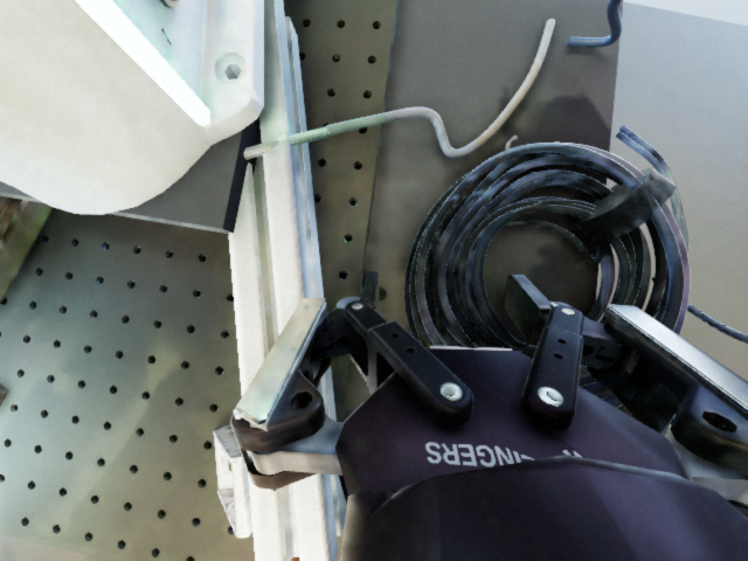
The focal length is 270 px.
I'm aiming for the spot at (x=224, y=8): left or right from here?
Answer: Left
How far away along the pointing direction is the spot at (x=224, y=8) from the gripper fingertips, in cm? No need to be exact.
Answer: ~2 cm
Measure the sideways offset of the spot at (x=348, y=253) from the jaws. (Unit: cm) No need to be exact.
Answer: 6 cm to the left
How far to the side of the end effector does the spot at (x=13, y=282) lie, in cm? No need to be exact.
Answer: 31 cm to the left
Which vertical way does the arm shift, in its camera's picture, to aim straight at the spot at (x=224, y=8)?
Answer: Up
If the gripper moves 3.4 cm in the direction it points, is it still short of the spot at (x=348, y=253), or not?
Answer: No
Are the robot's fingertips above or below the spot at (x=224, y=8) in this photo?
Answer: Below
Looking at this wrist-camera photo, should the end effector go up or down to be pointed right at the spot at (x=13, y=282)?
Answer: Down
